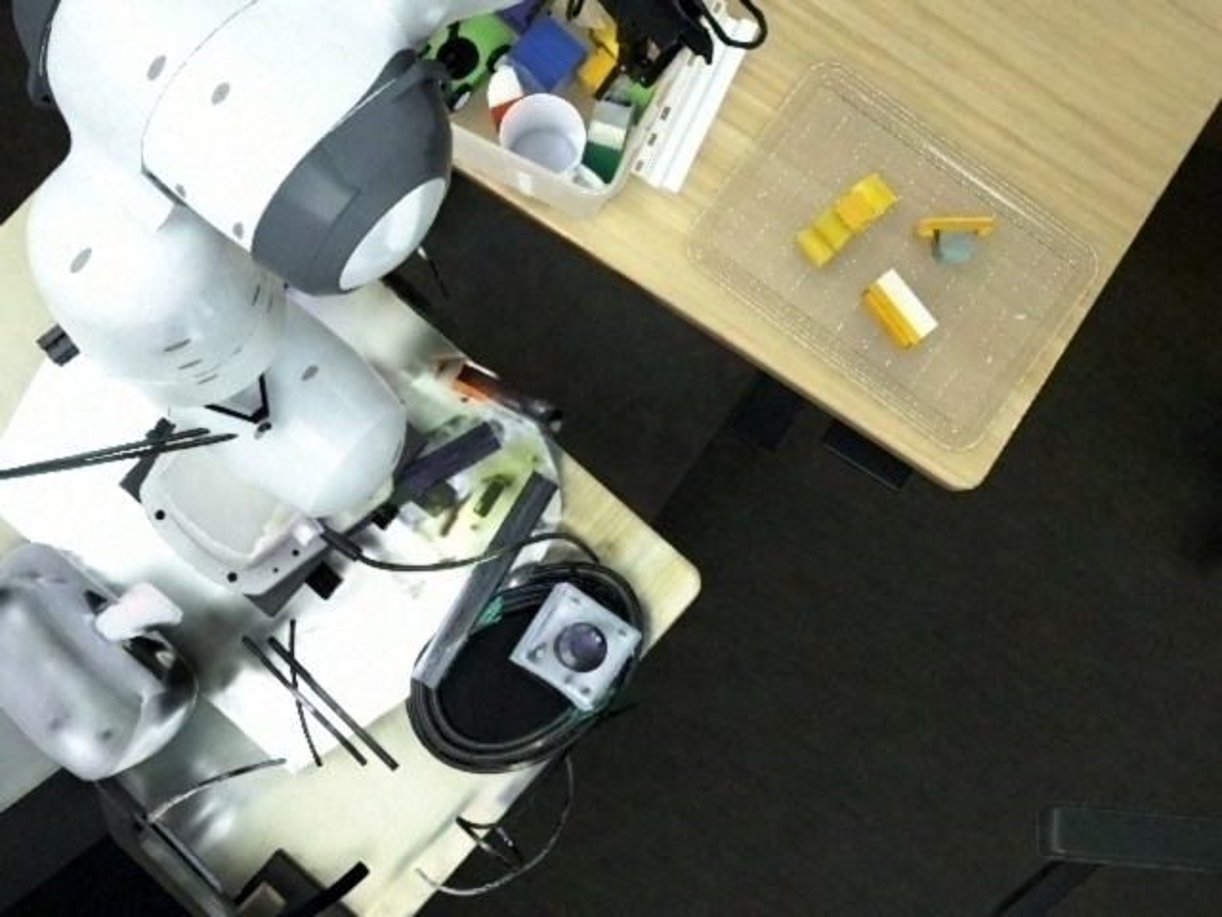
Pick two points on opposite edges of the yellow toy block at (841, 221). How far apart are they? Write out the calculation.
Physical size ≈ 9.5 cm
Edges: (804, 253), (885, 185)
Size in pixels = √((885 - 804)² + (253 - 185)²) = 106 px
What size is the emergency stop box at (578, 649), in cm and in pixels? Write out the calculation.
Physical size ≈ 8.8 cm
Edges: (530, 617), (616, 674)
Size in pixels = √((616 - 530)² + (674 - 617)²) = 103 px
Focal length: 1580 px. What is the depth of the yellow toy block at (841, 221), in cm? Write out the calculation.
Depth = focal length · physical size / size in pixels = 1580 · 9.5 / 106 = 141.6 cm
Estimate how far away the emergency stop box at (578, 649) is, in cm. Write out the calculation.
Depth = focal length · physical size / size in pixels = 1580 · 8.8 / 103 = 135.0 cm
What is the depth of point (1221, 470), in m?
2.237
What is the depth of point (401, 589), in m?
1.378
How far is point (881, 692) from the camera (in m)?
2.189
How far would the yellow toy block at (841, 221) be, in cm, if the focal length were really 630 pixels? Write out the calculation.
Depth = focal length · physical size / size in pixels = 630 · 9.5 / 106 = 56.5 cm
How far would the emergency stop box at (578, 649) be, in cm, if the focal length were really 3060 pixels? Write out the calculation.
Depth = focal length · physical size / size in pixels = 3060 · 8.8 / 103 = 261.4 cm
